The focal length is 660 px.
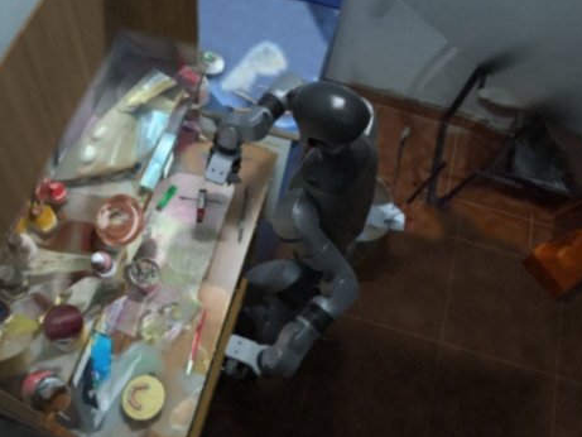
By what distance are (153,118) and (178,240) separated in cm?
33.8

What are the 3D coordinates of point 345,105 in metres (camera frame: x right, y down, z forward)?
(0.096, -0.200, 1.160)

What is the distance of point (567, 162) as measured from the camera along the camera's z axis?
98.91 inches

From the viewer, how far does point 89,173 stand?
1.297 meters

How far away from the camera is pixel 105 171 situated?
51.36 inches

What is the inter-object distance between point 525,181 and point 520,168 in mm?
52

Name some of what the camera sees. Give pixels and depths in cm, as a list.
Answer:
- orange block (558, 263): 240.7 cm

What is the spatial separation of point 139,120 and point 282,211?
357 millimetres

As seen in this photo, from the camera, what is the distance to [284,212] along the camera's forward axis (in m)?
1.291

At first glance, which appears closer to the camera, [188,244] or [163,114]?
[163,114]

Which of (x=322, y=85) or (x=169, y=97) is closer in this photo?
(x=322, y=85)

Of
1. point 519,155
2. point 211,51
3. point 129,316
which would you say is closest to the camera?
point 129,316

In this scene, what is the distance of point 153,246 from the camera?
1.566 m

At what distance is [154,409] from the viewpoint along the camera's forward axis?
138.7 cm

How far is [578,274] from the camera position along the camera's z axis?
2.390 metres

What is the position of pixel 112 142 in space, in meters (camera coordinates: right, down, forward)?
(-0.361, -0.155, 1.332)

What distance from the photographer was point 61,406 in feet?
3.574

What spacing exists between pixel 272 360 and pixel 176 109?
56.7 centimetres
